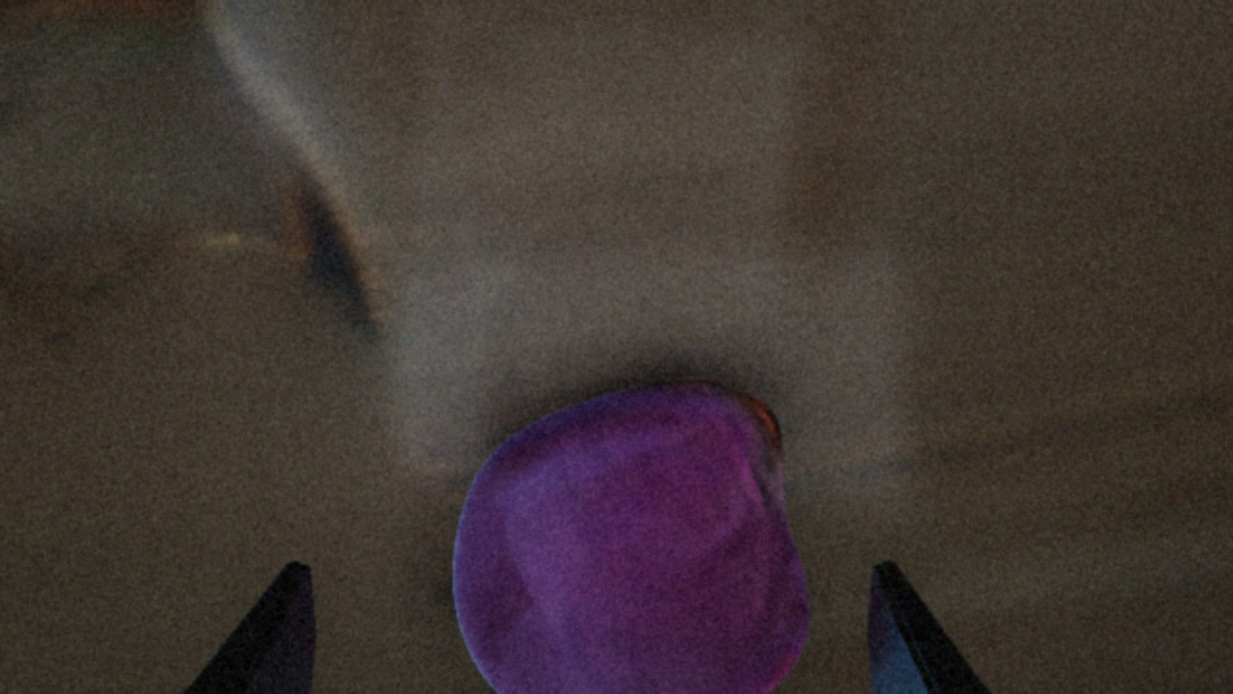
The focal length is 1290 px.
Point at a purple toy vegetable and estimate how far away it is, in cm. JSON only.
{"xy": [673, 577], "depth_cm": 16.0}
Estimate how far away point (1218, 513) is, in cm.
21.1
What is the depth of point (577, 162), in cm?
17.0
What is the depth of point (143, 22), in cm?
15.8
